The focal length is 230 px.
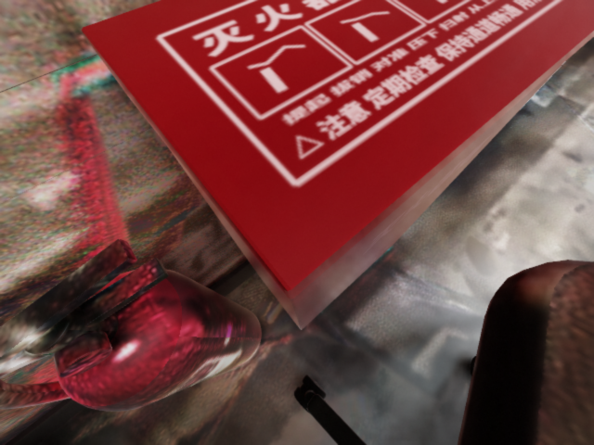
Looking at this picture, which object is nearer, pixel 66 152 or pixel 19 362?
pixel 19 362

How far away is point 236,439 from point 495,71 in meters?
0.673

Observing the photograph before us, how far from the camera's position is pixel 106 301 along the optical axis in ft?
0.547

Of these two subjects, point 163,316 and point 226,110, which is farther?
point 163,316

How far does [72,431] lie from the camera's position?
485 millimetres

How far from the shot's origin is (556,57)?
14.1 cm

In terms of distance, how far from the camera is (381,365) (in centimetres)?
52.2

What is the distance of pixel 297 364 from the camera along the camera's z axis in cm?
52.7

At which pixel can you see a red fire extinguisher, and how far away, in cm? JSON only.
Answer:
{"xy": [101, 336], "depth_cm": 16.4}

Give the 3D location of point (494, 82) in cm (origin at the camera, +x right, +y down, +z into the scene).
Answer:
(11.0, -7.9, 12.9)

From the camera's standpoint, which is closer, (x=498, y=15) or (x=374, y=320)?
(x=498, y=15)

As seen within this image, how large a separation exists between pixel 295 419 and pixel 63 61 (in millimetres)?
632

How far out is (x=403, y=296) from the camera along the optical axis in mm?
588

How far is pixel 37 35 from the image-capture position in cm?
13.4

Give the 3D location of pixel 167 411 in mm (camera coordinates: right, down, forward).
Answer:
(-278, 405, 496)

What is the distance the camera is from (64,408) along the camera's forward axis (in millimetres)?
443

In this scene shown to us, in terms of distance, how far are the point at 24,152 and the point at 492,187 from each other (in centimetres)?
98.8

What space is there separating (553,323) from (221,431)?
590 millimetres
